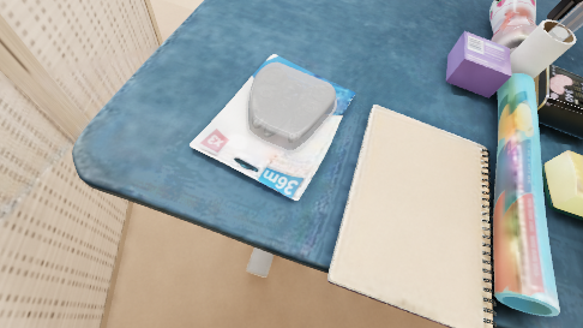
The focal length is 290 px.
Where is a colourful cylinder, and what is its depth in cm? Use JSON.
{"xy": [526, 232], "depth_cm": 26.7}
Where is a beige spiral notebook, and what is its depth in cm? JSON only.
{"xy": [433, 252], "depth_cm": 27.2}
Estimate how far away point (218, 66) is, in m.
0.36
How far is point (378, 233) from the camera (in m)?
0.27
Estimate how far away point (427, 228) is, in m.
0.28
